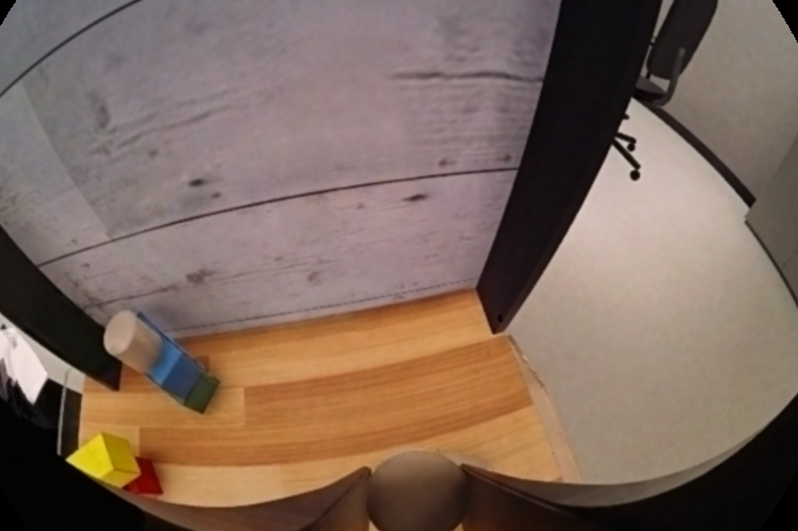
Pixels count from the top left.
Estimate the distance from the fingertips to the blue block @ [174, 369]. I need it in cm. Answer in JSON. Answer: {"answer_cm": 15.4}
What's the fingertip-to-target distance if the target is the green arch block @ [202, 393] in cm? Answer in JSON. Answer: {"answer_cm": 17.2}
